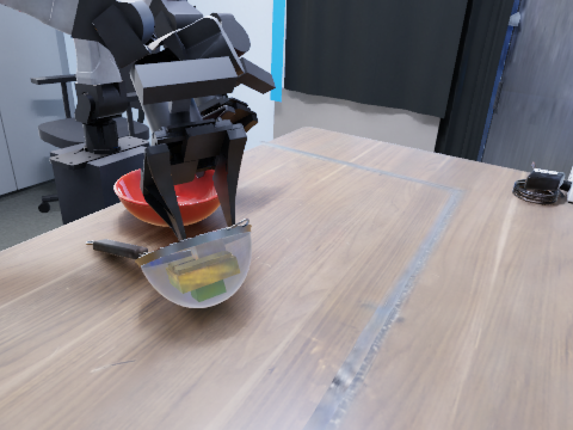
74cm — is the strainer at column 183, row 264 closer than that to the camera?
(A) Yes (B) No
A
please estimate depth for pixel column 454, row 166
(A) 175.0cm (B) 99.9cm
B
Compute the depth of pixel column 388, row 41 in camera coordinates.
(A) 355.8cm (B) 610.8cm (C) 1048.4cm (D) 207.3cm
D
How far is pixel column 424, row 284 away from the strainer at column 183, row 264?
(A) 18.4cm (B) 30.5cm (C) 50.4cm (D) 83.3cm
B
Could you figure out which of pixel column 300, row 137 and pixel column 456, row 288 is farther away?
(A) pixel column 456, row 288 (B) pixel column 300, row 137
B
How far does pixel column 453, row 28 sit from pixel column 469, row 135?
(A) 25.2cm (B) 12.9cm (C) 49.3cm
C
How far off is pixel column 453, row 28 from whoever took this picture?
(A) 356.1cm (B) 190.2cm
B
